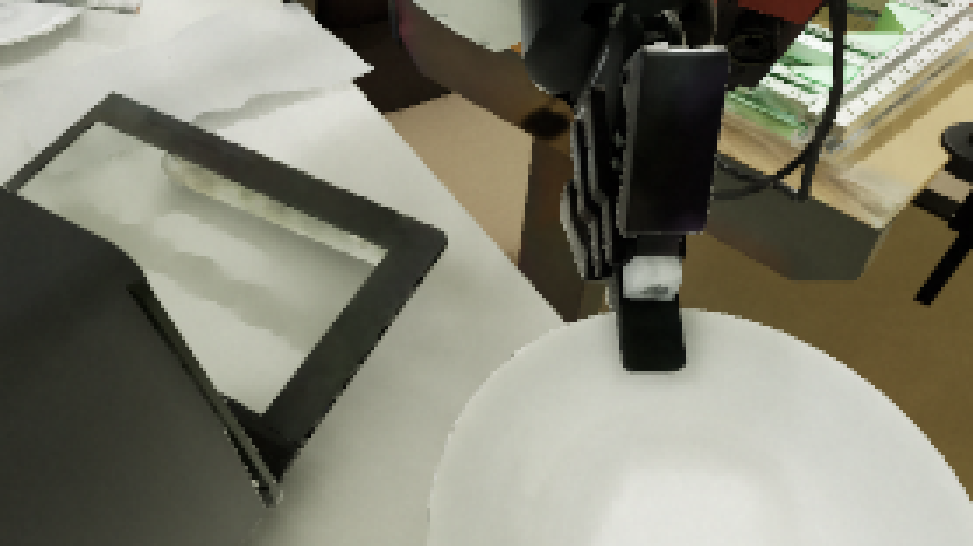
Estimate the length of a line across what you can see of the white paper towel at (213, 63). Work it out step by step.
True span ≈ 27.4 cm
Edge pixels: (14, 113), (328, 35)
Span in pixels = sqrt((328 - 14)^2 + (113 - 35)^2) = 324 px
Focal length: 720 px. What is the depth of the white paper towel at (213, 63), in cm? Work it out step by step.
Distance = focal length * true span / span in pixels = 720 * 27.4 / 324 = 60.9 cm
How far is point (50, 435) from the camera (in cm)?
19.5
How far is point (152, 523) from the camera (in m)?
0.257
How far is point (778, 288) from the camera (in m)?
1.507
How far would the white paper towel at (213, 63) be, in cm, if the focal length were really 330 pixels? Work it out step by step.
Distance = focal length * true span / span in pixels = 330 * 27.4 / 324 = 27.9 cm
